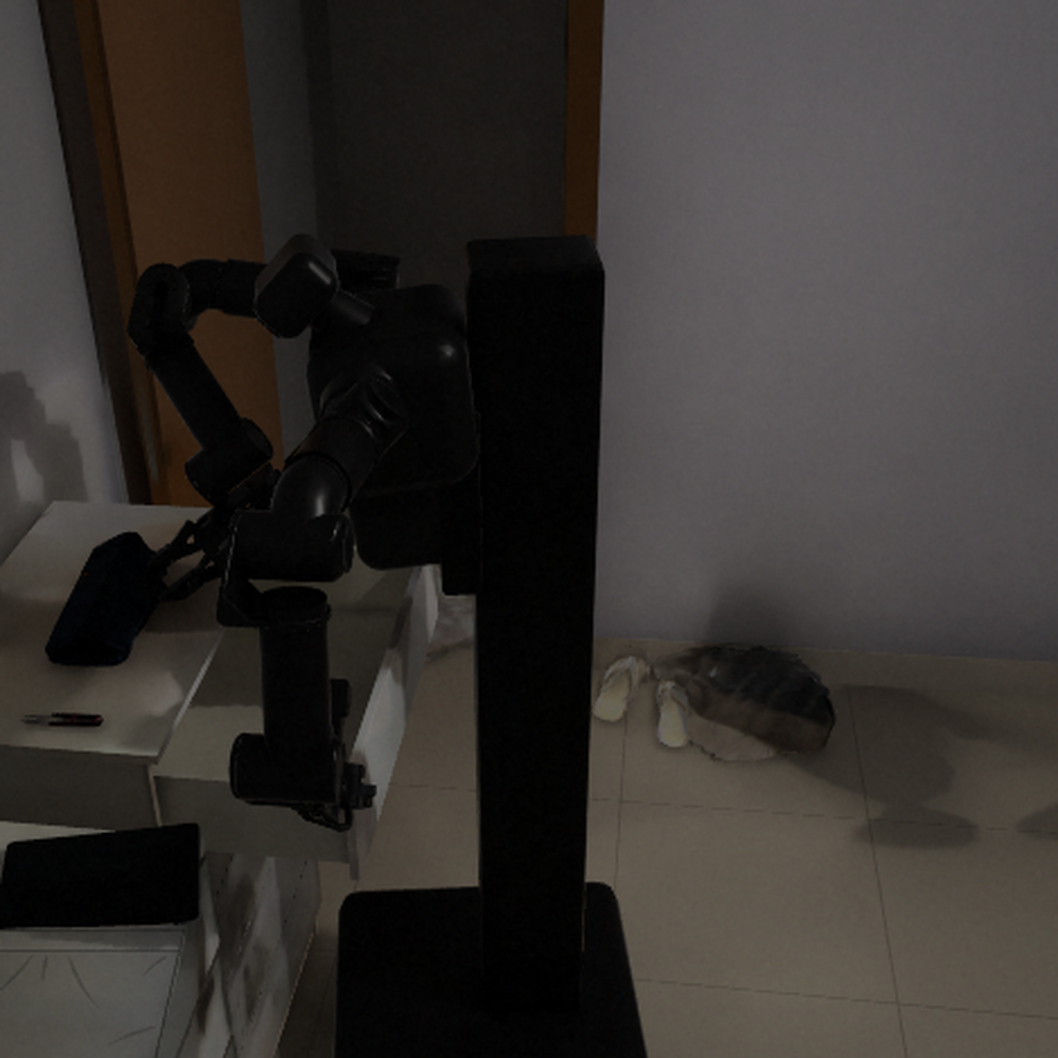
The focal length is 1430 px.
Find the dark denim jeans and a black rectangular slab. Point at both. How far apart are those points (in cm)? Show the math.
Dark denim jeans: pixel (113, 598), depth ~ 221.6 cm
Black rectangular slab: pixel (150, 878), depth ~ 182.0 cm
Gap in the image plane ~ 39.2 cm
Depth gap = 221.6 - 182.0 = 39.6 cm
Distance = sqrt(gap in the image plane**2 + depth gap**2) = sqrt(39.2**2 + 39.6**2) = 55.7 cm
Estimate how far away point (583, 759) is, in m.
2.30
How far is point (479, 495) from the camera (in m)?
2.02
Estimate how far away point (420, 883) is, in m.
3.25
